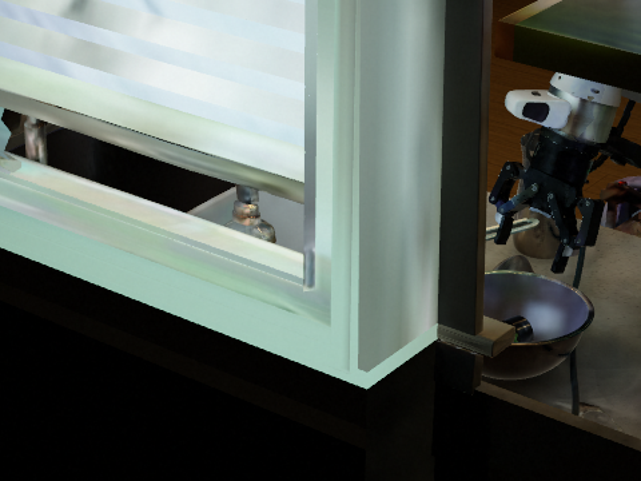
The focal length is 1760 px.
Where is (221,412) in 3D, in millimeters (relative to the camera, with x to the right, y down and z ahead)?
(-126, 218, 2238)

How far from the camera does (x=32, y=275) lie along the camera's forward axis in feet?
7.576

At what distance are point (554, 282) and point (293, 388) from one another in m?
0.368

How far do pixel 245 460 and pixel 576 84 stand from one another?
0.631m

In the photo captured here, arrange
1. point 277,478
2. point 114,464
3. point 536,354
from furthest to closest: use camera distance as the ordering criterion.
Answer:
point 114,464 → point 277,478 → point 536,354

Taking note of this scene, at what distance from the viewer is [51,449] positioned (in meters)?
2.484

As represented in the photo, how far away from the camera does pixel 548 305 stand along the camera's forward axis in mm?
2216

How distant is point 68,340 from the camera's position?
2.372 metres

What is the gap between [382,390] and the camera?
185.6cm

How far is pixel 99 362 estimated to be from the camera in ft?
7.710

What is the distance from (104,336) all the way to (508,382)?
0.528 metres

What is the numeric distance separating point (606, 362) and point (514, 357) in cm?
16.5

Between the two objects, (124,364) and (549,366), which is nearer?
(549,366)

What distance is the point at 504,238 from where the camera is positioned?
2209 millimetres

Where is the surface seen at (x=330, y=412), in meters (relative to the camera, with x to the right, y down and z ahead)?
(0.012, 0.201, 2.063)

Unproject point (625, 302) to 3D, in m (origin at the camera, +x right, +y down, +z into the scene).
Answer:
(0.401, 0.082, 2.318)

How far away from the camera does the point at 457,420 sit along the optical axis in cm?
194.8

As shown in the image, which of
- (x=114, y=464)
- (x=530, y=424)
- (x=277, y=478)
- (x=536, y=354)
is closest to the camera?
(x=530, y=424)

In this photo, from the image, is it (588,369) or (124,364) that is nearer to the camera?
(588,369)

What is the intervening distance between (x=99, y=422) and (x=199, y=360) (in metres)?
0.291

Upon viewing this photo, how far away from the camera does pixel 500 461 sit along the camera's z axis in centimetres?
193.1

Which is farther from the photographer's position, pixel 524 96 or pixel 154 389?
pixel 154 389

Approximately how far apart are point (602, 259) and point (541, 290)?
0.240 meters
